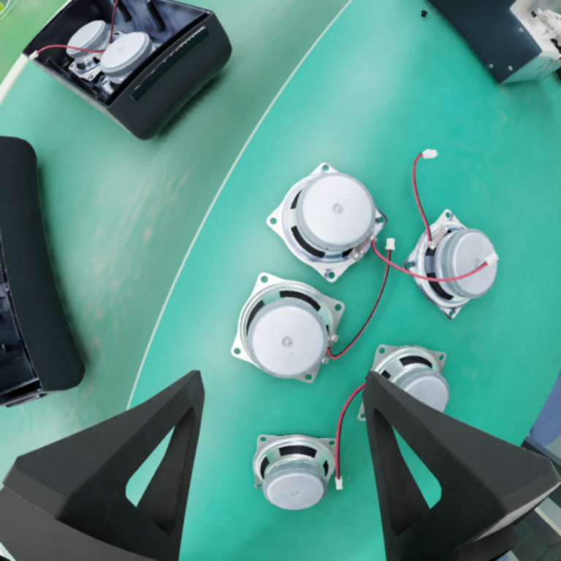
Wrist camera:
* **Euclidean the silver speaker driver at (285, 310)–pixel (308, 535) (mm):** 247
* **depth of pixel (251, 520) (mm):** 192
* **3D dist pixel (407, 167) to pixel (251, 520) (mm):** 338
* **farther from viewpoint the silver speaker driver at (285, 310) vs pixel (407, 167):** pixel (407, 167)
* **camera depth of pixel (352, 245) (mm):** 152
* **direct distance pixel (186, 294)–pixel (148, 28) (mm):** 262
